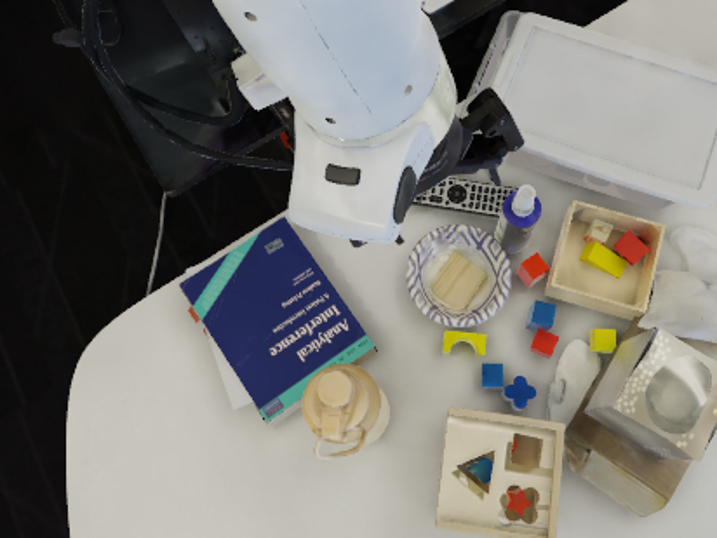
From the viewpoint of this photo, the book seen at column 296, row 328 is 981 mm away.
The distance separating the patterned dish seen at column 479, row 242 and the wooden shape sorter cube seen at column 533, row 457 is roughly 307 mm.
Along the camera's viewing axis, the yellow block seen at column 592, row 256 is 981 mm out.
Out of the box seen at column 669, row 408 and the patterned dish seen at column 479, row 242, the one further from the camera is the patterned dish.
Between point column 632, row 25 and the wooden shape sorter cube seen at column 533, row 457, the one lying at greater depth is point column 632, row 25.
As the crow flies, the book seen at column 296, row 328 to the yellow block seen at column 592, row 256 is 435 mm.
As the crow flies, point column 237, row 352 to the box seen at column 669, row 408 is 560 mm.
